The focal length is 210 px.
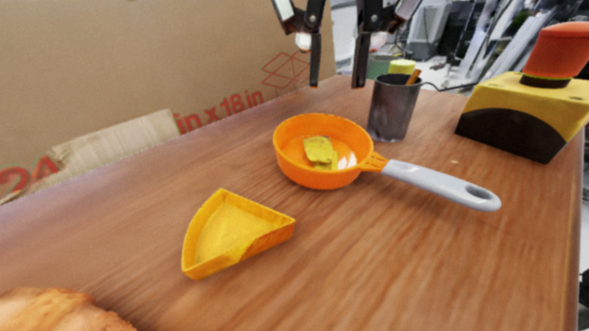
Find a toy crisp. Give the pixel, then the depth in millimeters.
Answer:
[324,152], 191 millimeters

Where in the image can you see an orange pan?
(294, 135)

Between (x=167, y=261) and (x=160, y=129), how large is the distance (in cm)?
21.2

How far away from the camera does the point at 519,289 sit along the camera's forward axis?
0.120m

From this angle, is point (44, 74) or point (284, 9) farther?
point (44, 74)

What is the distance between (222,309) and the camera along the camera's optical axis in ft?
0.373

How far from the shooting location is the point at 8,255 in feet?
0.461

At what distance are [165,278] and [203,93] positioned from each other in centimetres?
26.3

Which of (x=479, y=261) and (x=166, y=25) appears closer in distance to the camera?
(x=479, y=261)

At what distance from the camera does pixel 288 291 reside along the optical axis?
4.74 inches

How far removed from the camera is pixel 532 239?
0.142 metres

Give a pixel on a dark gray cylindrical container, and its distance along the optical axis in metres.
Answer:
[397, 109], 0.209 metres

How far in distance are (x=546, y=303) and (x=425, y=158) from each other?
0.403 feet

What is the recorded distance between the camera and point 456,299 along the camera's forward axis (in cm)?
11.7

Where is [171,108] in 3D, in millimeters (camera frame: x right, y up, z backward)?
(-176, 82, -282)

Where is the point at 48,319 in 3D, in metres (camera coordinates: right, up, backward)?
(-0.103, -0.065, -0.083)

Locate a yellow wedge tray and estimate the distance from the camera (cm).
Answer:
(230, 214), 15.7 cm

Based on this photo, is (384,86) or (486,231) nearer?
(486,231)

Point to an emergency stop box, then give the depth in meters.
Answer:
(528, 117), 0.192 meters

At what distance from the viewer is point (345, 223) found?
6.10 inches

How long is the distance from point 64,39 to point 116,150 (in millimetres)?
125

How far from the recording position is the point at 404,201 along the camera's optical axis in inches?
6.65
